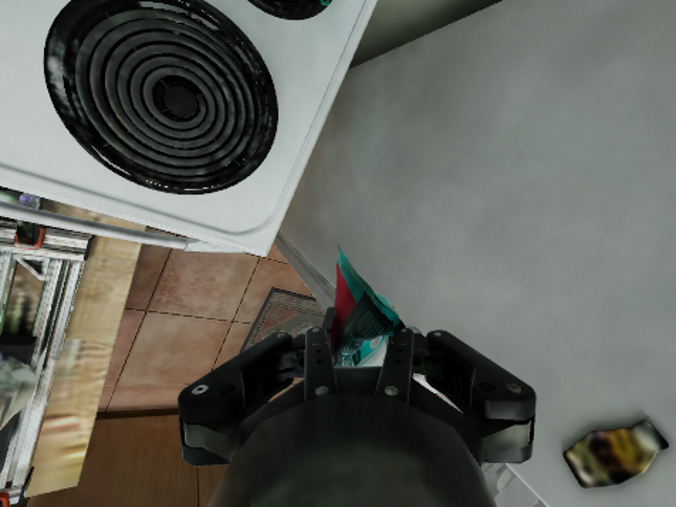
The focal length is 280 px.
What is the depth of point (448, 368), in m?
0.15
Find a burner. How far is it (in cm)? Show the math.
Pixel: (185, 104)
Edge pixels: (138, 163), (191, 20)
Apparent size = sqrt((191 - 138)^2 + (163 - 20)^2) = 153 px
True size: about 18.8 cm
Depth = focal length * true size / apparent size = 280 * 18.8 / 153 = 34.4 cm
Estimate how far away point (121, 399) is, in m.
1.23
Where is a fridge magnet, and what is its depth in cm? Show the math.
Pixel: (594, 466)
Edge pixels: (572, 474), (658, 431)
Apparent size = sqrt((658 - 572)^2 + (474 - 431)^2) = 96 px
True size: about 8.5 cm
Depth = focal length * true size / apparent size = 280 * 8.5 / 96 = 24.8 cm
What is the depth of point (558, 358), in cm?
30.7
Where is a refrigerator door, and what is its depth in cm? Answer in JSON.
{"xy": [320, 294], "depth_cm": 72.3}
